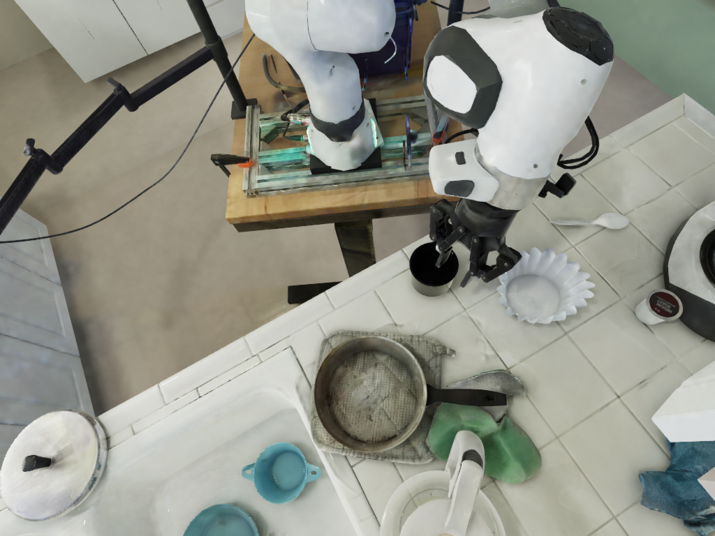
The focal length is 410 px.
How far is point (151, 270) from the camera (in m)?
1.823
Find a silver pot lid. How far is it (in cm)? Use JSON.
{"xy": [43, 456], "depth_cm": 61.4}
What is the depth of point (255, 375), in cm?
66.0
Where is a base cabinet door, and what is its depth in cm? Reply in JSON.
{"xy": [34, 304], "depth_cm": 148.7}
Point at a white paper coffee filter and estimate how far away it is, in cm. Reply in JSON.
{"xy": [549, 283], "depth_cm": 67.7}
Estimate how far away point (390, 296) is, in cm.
69.6
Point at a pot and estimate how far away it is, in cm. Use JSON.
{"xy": [481, 396], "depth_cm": 56.2}
